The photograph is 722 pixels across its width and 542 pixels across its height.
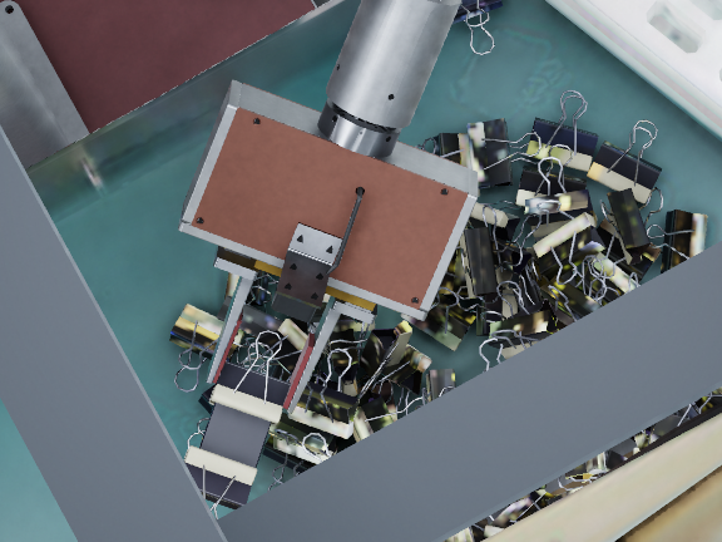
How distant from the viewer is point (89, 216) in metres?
2.29

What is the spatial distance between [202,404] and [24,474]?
0.401ft

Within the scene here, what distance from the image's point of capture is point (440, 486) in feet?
3.61

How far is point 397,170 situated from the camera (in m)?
2.01

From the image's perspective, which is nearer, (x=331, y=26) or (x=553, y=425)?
(x=553, y=425)

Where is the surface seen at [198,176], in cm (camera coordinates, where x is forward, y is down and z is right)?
(201.6, -5.4, -9.2)

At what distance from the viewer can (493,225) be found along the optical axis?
88.28 inches

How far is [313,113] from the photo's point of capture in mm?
2037

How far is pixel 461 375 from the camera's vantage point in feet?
7.44

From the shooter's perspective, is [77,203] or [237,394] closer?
[237,394]

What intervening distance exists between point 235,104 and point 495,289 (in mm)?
288

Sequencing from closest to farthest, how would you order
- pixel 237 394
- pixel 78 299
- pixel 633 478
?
pixel 78 299 < pixel 633 478 < pixel 237 394

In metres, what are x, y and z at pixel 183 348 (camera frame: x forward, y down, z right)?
(2.274, 0.049, -0.113)

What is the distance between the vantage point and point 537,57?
2293 mm

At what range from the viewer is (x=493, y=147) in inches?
89.12

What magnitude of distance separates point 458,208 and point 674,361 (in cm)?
91.9

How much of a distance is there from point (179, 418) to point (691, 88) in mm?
387
